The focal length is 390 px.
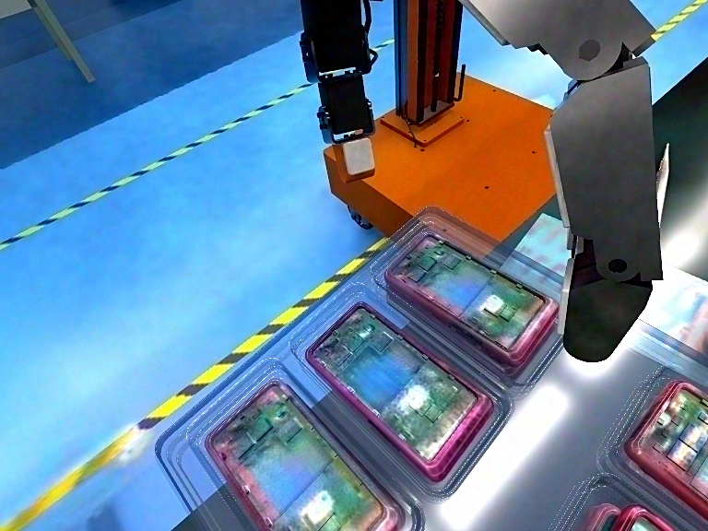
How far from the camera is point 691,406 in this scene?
0.24 m

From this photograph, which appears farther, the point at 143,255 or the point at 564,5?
the point at 143,255

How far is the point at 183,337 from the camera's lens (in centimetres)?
117.4

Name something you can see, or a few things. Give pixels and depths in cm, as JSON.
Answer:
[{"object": "red framed board", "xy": [443, 268], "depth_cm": 32.0}]

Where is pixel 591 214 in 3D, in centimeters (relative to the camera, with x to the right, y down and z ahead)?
(7.2, -1.6, 12.0)

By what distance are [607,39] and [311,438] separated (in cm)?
24.5

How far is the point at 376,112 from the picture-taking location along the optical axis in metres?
1.79

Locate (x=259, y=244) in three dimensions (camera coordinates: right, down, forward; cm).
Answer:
(-32.9, -7.2, 137.0)

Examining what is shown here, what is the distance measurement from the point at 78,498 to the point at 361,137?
112.5 centimetres

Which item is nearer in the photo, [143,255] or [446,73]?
[446,73]

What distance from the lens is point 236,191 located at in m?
1.56

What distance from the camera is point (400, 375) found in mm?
270

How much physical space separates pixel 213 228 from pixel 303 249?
37.2cm

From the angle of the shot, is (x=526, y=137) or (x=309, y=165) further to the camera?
(x=309, y=165)

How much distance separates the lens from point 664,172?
40.6 cm

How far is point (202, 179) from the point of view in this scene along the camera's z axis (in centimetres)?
162.9

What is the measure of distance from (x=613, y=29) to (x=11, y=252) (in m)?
1.94

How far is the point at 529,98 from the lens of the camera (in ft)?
5.68
